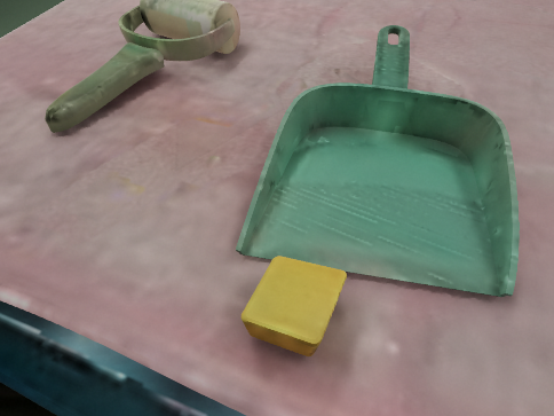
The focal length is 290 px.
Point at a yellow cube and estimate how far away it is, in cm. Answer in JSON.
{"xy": [292, 303], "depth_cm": 12.2}
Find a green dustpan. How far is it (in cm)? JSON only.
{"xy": [450, 161], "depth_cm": 20.0}
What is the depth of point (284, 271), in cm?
13.1
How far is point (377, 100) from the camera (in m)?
0.20
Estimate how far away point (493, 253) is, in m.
0.16
